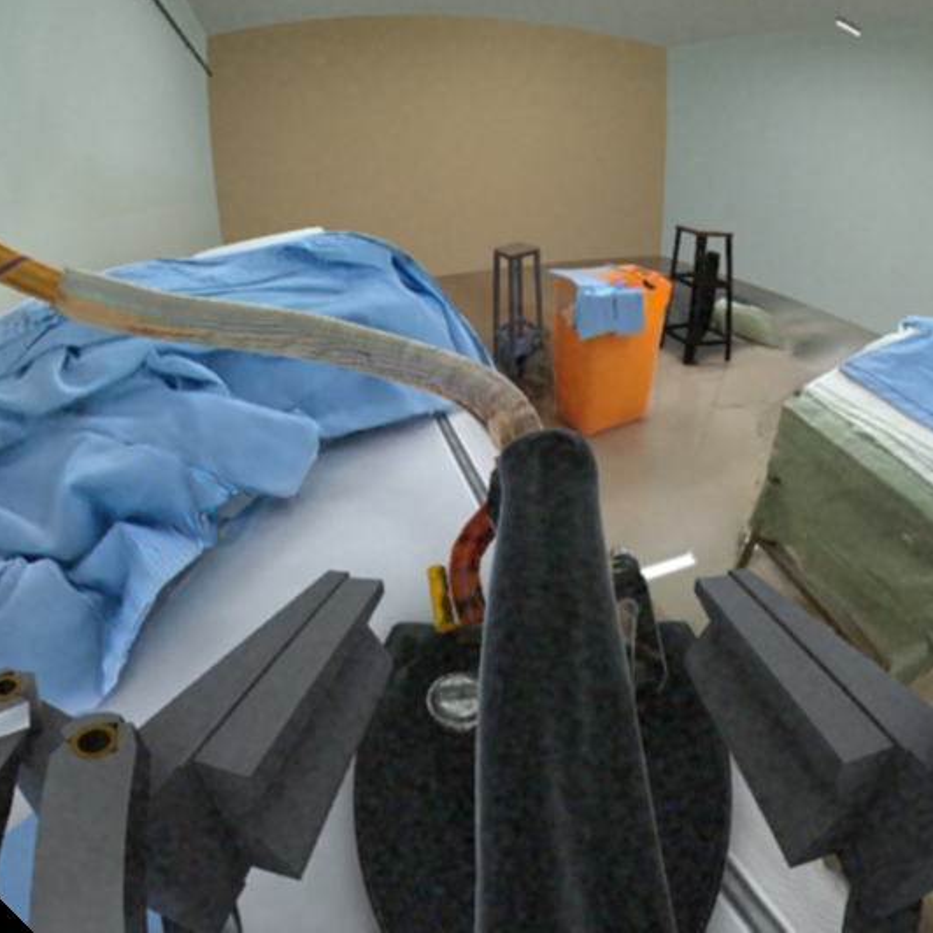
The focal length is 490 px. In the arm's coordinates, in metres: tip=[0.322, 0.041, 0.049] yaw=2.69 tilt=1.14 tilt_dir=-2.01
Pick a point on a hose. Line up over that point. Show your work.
Hose: pixel (51, 284)
Going straight down, the gripper lands at: (538, 668)
Error right in the picture ≈ -0.183 m
Error up in the picture ≈ 0.063 m
Picture right, in the arm's axes = (cos(yaw), sin(yaw)) = (cos(2.69), sin(2.69)) = (-0.900, 0.436)
Picture up, in the arm's axes = (-sin(yaw), cos(yaw)) = (-0.436, -0.900)
Move = error right × picture right + error up × picture up = -0.183 × (-0.900, 0.436) + 0.063 × (-0.436, -0.900) = (0.137, -0.136) m
Goal = tip + move = (0.322, 0.041) + (0.137, -0.136) = (0.459, -0.095) m
Length of the move = √(0.137² + (-0.136)²) = 0.193 m
Lined up already (within 0.02 m)? 0.193 ≥ 0.02, so no
